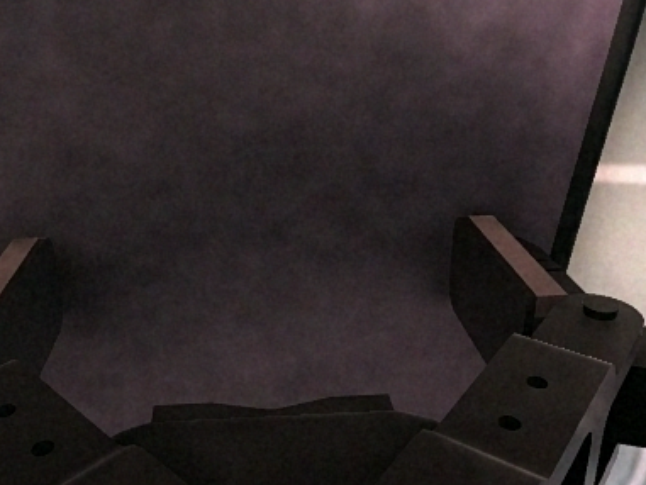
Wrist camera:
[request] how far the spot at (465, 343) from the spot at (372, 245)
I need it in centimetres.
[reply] Somewhere around 3.4 cm.
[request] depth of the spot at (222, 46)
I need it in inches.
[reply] It's 5.2 in away.
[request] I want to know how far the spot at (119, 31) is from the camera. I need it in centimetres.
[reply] 12.7 cm from the camera.
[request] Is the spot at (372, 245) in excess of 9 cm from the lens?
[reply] yes
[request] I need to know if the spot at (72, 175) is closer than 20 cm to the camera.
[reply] yes
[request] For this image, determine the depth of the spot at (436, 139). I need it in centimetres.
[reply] Close to 14.5 cm.
